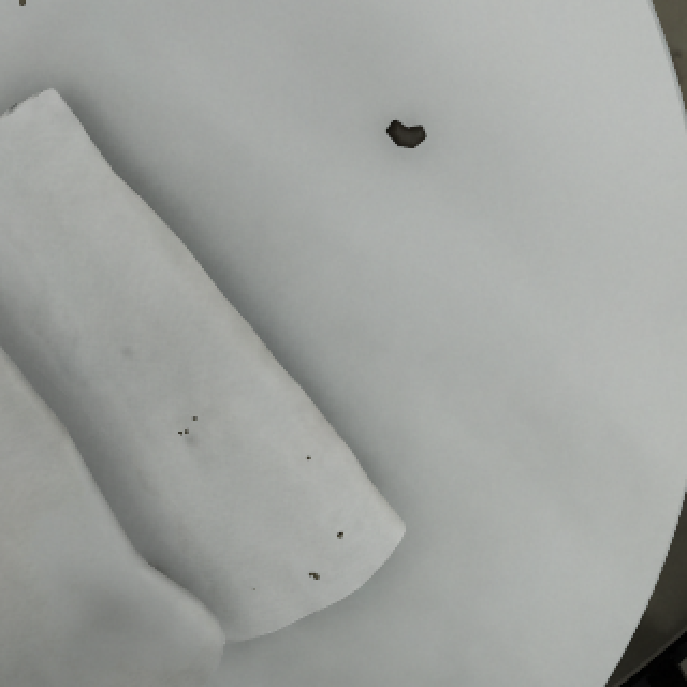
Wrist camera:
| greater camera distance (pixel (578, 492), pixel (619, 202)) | Pixel (578, 492) |
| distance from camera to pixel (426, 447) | 7 in |
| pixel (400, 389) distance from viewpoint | 7 in |
